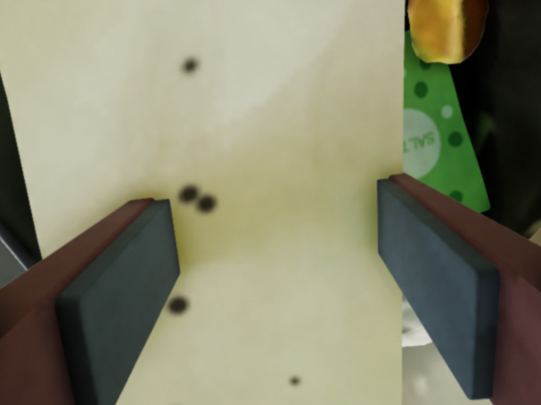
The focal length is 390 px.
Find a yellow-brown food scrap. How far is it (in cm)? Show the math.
Pixel: (463, 7)
Edge pixels: (409, 17), (489, 6)
Apparent span = sqrt((489 - 409)^2 + (17 - 6)^2) = 81 px
Real span: about 3.8 cm
Distance = focal length * real span / apparent span = 390 * 3.8 / 81 = 18.3 cm
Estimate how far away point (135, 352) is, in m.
0.065
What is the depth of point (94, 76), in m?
0.082
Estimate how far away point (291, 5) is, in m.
0.085
